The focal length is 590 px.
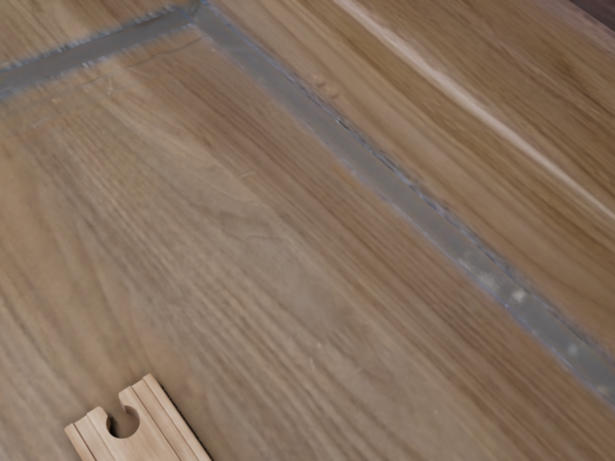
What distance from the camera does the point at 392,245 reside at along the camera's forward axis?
0.318m

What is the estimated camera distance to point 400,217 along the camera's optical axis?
33.0cm

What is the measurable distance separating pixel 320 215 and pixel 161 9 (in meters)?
0.189

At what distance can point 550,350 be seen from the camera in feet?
0.980

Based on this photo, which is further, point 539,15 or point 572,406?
point 539,15

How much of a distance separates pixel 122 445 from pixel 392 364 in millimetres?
125

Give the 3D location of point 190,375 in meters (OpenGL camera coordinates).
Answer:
(-0.052, -0.064, -0.260)

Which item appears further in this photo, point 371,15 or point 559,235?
point 371,15

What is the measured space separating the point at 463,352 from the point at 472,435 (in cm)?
4.0

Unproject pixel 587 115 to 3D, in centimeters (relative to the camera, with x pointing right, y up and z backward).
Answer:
(19.4, 8.0, -40.8)

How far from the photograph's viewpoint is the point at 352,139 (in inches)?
14.04

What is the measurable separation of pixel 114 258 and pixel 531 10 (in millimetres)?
377

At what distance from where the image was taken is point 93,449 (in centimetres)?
22.9

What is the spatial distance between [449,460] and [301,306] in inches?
3.79

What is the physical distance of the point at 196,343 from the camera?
10.60 inches

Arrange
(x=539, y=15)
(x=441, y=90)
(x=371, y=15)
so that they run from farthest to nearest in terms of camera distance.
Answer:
(x=539, y=15), (x=371, y=15), (x=441, y=90)

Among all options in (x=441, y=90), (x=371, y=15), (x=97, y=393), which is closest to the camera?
(x=97, y=393)

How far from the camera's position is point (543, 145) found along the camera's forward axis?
0.383 m

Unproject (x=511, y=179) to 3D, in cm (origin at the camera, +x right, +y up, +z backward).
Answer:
(12.5, 3.1, -36.1)

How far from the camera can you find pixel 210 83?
14.28 inches

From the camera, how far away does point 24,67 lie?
1.129 feet

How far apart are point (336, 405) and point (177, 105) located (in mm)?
196

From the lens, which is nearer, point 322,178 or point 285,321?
point 285,321
